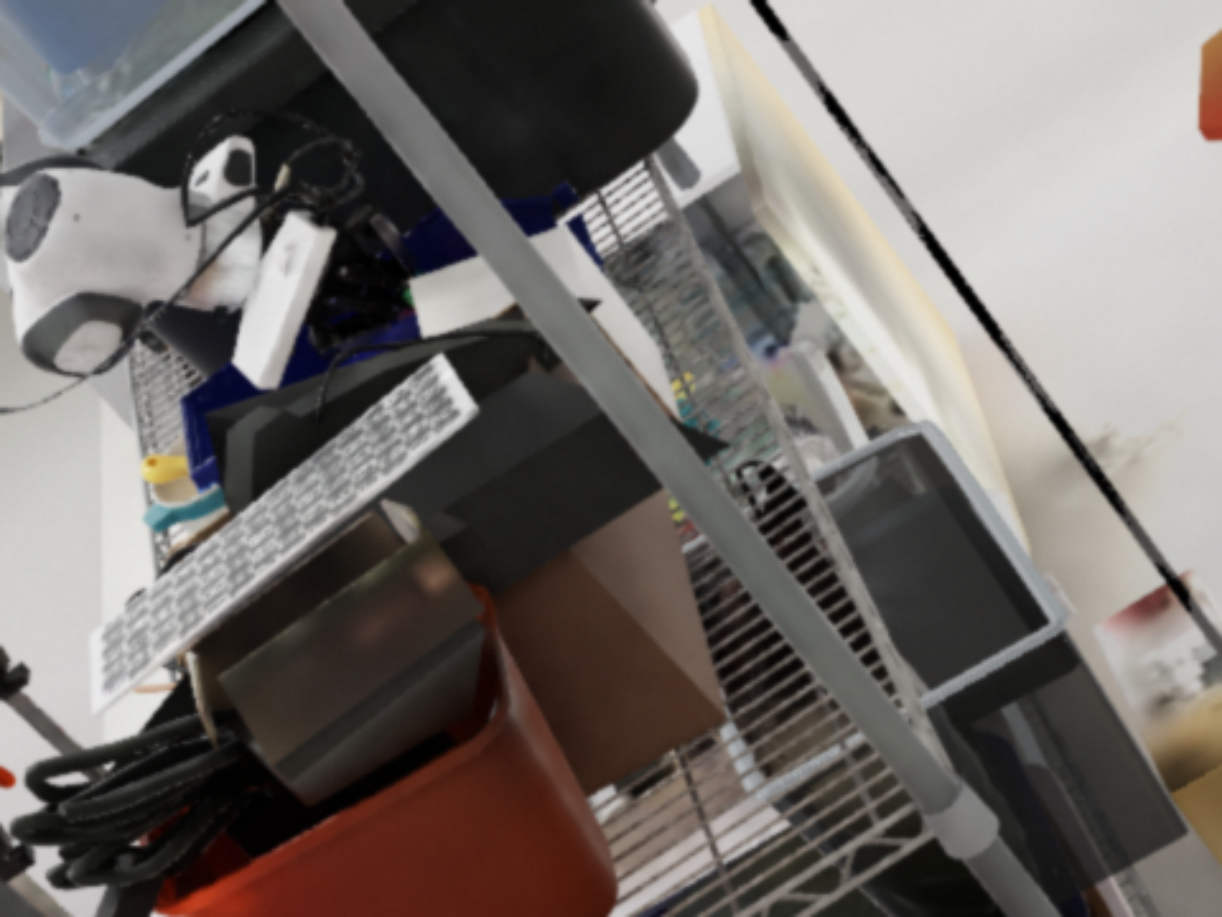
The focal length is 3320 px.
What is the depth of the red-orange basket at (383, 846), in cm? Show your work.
Actual size ≈ 29.0 cm
Edges: (98, 886), (537, 706)
Size in pixels = sqrt((537 - 98)^2 + (886 - 706)^2) = 474 px
Depth = focal length * actual size / size in pixels = 3320 * 29.0 / 474 = 203.1 cm
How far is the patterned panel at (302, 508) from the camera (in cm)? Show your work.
Actual size ≈ 29.5 cm
Edges: (91, 677), (460, 382)
Size in pixels = sqrt((460 - 91)^2 + (677 - 382)^2) = 472 px
Depth = focal length * actual size / size in pixels = 3320 * 29.5 / 472 = 207.5 cm
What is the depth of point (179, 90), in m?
2.72
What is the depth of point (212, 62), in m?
2.71
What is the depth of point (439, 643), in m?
1.90
